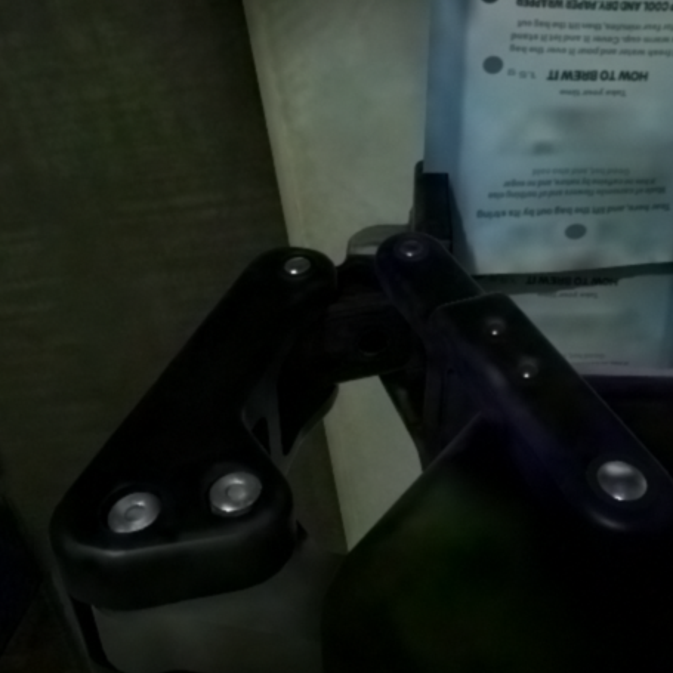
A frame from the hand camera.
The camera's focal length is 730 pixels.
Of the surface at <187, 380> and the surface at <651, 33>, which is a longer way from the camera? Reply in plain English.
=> That's the surface at <651, 33>.
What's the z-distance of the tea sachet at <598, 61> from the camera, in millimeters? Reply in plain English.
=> I'd say 135 millimetres.
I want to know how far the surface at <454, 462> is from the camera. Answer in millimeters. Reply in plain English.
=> Estimated at 87 millimetres.
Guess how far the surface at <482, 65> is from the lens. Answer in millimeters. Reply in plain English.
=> I'd estimate 138 millimetres.
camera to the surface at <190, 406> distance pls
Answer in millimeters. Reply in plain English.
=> Roughly 94 millimetres.
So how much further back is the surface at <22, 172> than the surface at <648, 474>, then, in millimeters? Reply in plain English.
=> 734 millimetres behind.
